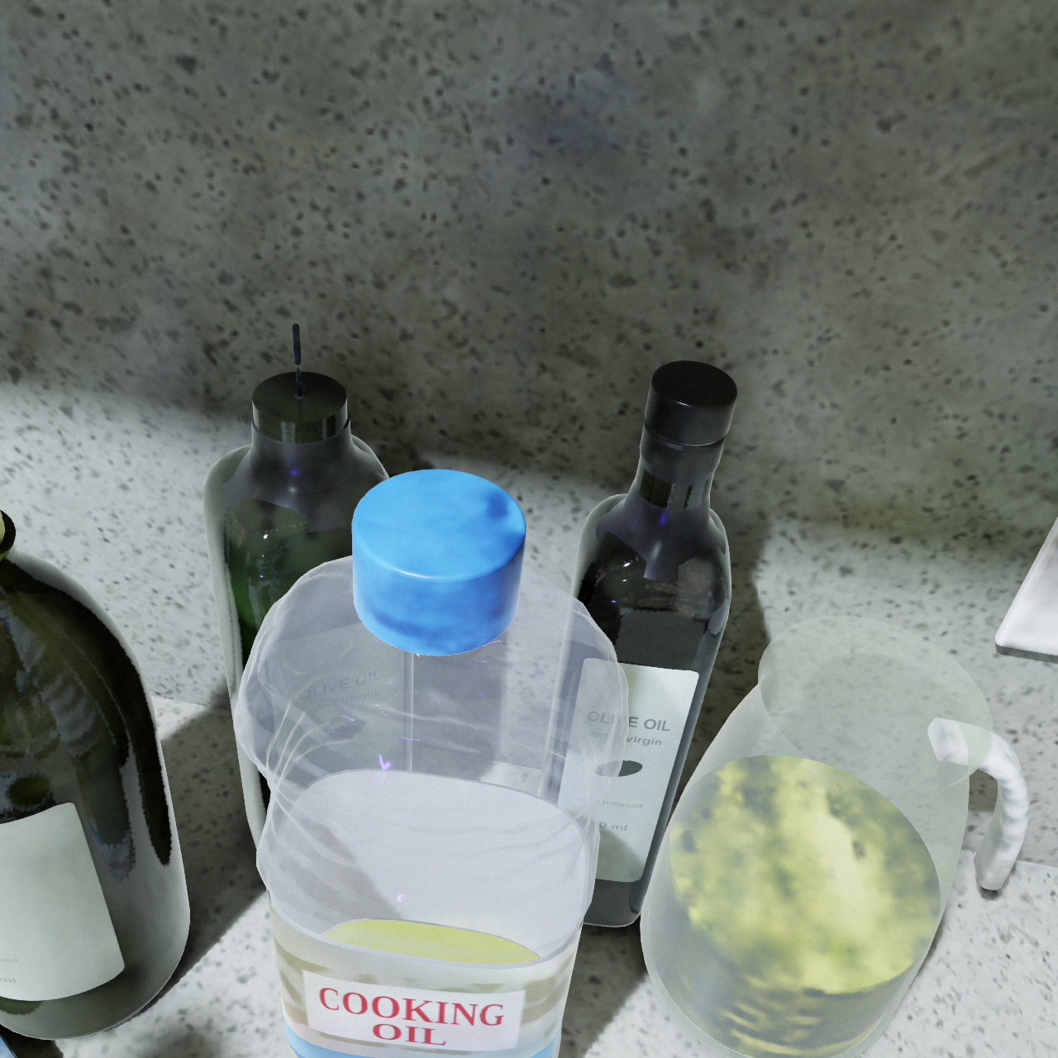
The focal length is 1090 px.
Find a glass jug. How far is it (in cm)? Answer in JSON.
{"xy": [874, 817], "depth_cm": 35.9}
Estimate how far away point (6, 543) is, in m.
0.322
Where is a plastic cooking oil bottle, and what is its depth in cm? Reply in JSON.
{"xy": [420, 844], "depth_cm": 30.0}
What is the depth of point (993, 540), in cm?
42.3
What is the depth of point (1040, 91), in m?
0.321
